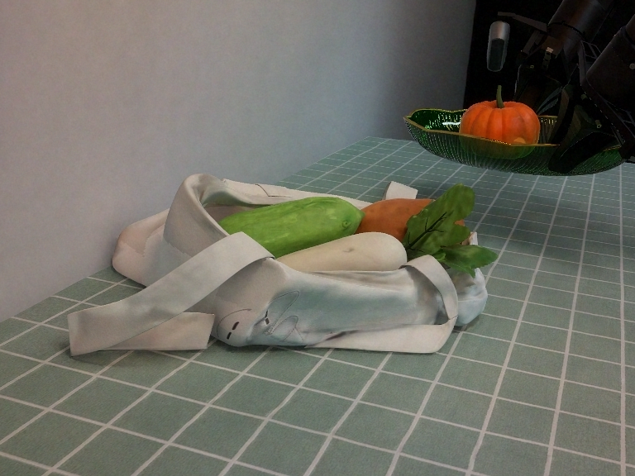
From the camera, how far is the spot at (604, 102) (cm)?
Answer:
The spot at (604, 102) lies at roughly 67.3 centimetres from the camera.
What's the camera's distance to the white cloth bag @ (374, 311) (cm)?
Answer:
The z-distance from the camera to the white cloth bag @ (374, 311) is 56.3 centimetres.
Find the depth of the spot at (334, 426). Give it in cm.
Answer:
The spot at (334, 426) appears at a camera distance of 46.3 centimetres.
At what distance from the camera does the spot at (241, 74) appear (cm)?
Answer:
The spot at (241, 74) sits 89.5 centimetres from the camera.
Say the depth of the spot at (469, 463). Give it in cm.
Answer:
The camera is separated from the spot at (469, 463) by 43.8 centimetres.
